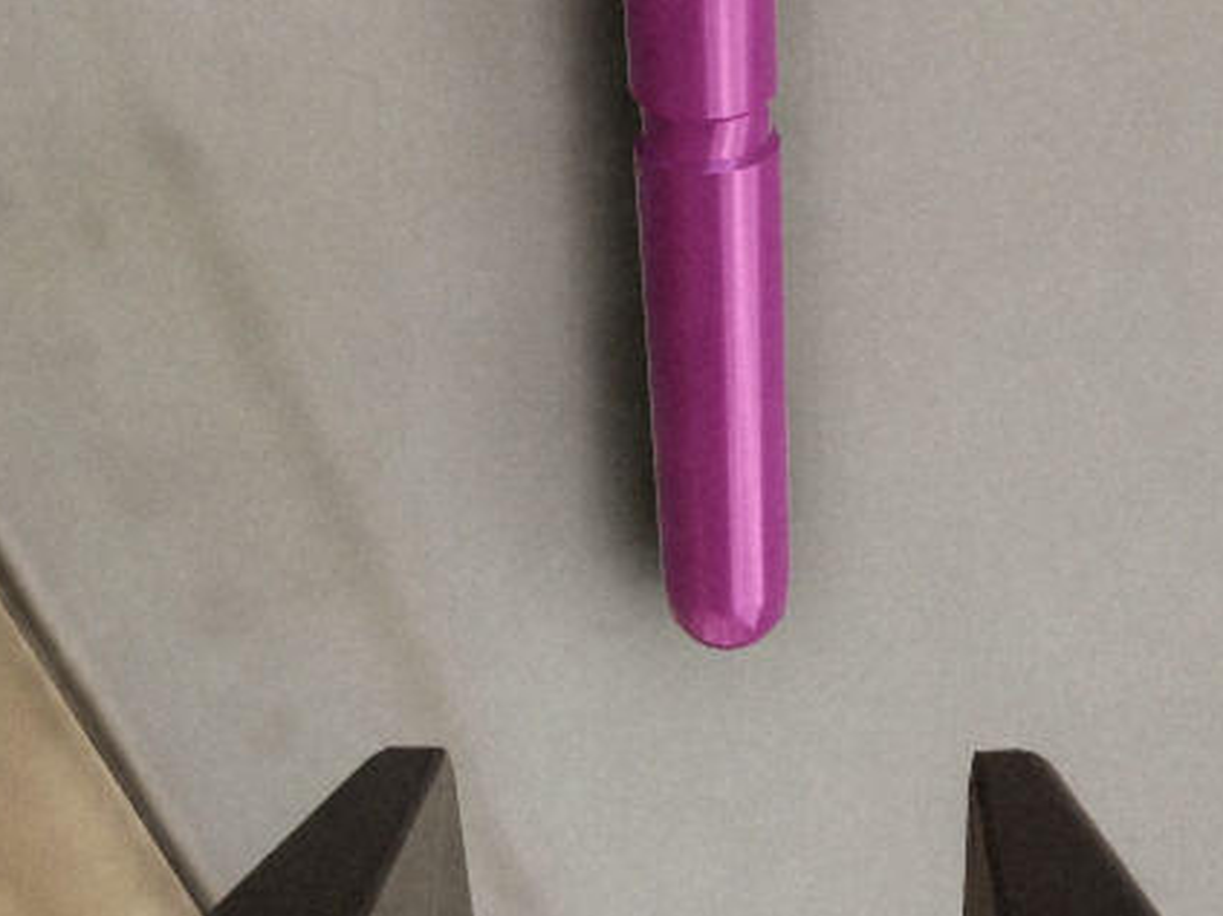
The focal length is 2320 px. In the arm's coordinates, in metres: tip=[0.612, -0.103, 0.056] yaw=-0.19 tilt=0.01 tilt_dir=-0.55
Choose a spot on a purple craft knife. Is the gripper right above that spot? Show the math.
Purple craft knife: at (732, 510)
Where the gripper would land: (737, 451)
Offset right in the picture ≈ 0.000 m
Offset up in the picture ≈ -0.004 m
Picture right, in the arm's axes = (cos(yaw), sin(yaw)) = (cos(-0.19), sin(-0.19)) = (0.982, -0.189)
Picture up, in the arm's axes = (-sin(yaw), cos(yaw)) = (0.189, 0.982)
Move = offset right × picture right + offset up × picture up = 0.000 × (0.982, -0.189) + (-0.004) × (0.189, 0.982) = (-0.001, -0.004) m
Target = tip + move = (0.612, -0.103) + (-0.001, -0.004) = (0.611, -0.107) m
Length of the move = √((-0.001)² + (-0.004)²) = 0.004 m
Lined up (within 0.02 m)? 0.004 < 0.02, so yes
